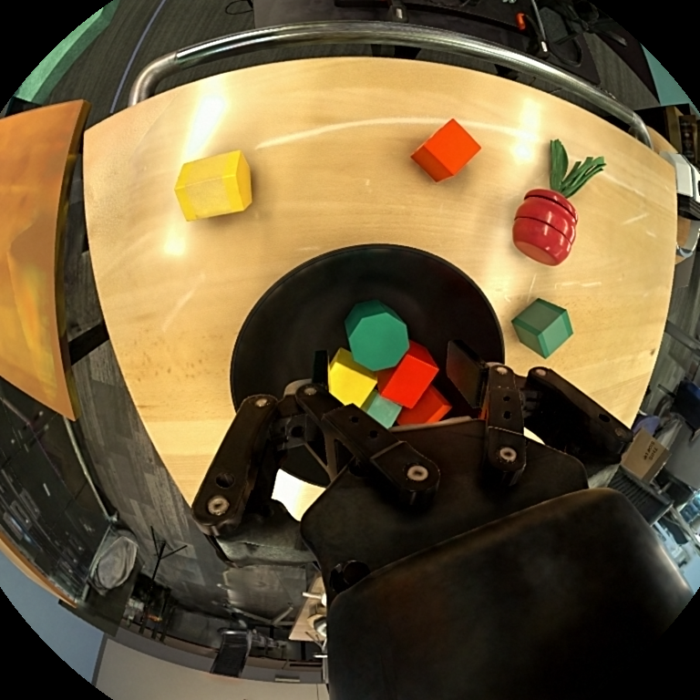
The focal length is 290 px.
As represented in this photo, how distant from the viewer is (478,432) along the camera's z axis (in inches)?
3.31

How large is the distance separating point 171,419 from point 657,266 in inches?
24.02

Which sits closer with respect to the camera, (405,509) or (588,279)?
(405,509)

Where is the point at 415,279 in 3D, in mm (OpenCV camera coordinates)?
(43, -47, 185)

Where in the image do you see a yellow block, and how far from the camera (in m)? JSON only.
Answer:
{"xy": [212, 193], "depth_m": 0.141}

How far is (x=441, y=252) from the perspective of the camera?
0.663ft

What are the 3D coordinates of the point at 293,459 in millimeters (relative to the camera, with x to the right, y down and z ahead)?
(-41, 79, 196)

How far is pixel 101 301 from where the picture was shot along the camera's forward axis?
7.31 inches

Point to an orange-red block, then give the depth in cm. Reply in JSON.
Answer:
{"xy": [400, 376], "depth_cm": 19.1}

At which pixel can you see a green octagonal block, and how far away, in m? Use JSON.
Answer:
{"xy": [381, 331], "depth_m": 0.178}

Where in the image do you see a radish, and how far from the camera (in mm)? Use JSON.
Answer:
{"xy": [550, 243], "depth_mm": 158}

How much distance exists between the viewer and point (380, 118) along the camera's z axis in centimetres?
16.0

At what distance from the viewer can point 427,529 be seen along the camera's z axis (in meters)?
0.055

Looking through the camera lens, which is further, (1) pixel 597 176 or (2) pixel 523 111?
(1) pixel 597 176

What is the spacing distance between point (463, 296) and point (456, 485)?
130 mm

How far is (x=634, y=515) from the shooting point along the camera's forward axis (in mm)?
26

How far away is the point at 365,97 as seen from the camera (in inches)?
5.98

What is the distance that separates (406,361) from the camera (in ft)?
0.612

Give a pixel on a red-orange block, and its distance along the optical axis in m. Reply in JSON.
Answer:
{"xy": [433, 158], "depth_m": 0.150}

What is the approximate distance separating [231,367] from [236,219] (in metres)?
0.106

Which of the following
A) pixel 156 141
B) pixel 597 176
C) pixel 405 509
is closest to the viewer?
pixel 405 509
